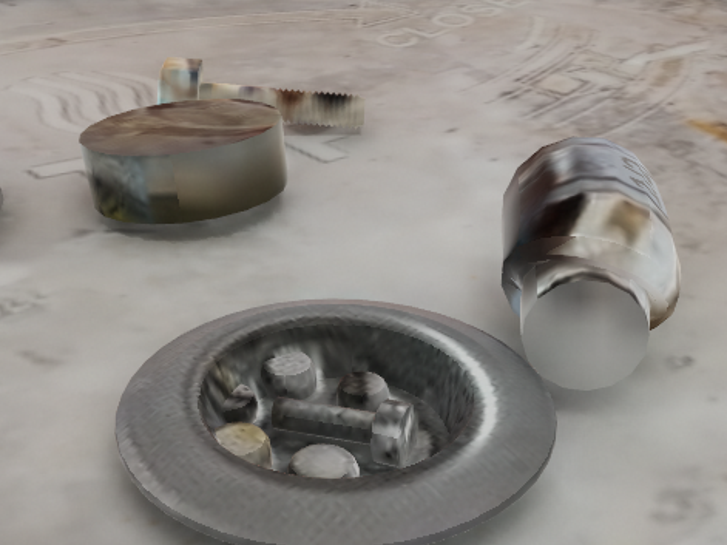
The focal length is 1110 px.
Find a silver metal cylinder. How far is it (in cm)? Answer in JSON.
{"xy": [585, 301], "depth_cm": 16.9}
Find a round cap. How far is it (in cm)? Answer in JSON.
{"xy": [213, 176], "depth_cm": 22.5}
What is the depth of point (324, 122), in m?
0.28
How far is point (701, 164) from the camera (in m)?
0.26
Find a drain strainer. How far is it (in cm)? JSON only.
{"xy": [244, 408], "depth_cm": 17.1}
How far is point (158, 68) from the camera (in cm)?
32.8
